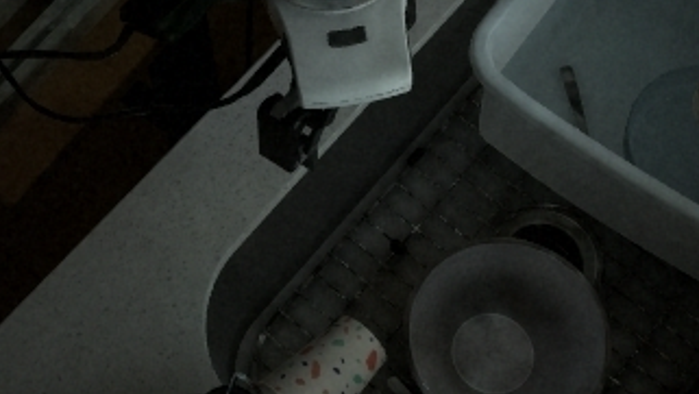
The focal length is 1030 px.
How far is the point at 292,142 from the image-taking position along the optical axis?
66.3 centimetres

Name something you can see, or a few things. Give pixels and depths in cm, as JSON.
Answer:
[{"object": "white speckled cup", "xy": [308, 375], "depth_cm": 95.5}, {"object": "grey bowl", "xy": [506, 373], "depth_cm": 104.1}, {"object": "wire sink grid", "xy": [414, 159], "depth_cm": 112.6}]

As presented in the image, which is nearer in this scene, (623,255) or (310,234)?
(310,234)

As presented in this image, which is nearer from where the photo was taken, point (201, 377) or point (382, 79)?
point (382, 79)

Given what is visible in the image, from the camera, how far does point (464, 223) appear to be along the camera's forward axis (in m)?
1.13

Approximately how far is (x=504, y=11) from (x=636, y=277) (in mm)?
318

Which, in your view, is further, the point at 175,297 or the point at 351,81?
the point at 175,297

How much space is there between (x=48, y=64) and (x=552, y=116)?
0.53 metres

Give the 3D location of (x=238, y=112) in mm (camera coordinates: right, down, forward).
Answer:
(-98, -75, 898)

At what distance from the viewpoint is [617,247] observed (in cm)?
112.6

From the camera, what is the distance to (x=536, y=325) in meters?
1.05

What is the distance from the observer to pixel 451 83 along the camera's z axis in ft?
3.72

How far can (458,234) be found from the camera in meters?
1.12

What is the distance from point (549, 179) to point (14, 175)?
558 mm

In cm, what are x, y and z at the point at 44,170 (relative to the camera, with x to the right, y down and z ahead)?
(-31.8, -2.7, 105.8)

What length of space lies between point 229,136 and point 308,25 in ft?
1.12

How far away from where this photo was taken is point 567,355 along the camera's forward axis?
103.0cm

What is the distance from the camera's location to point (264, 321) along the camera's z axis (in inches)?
41.59
